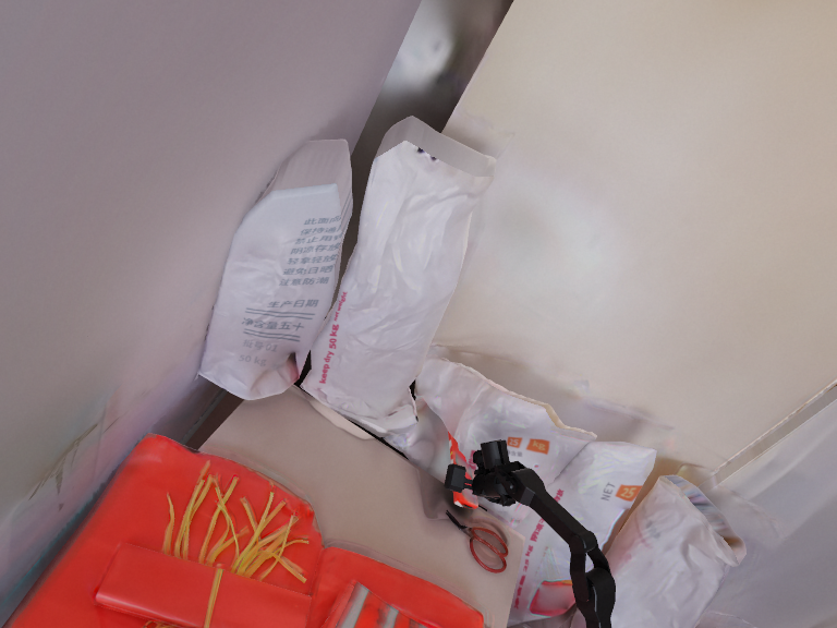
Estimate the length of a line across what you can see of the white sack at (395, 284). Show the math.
True size ≈ 76.3 cm
Opposite edges: (352, 421), (443, 134)
Size in the image = √((443 − 352)² + (421 − 134)²) = 301 px
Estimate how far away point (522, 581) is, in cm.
166.5
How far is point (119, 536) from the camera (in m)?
1.03
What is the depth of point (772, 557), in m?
1.83
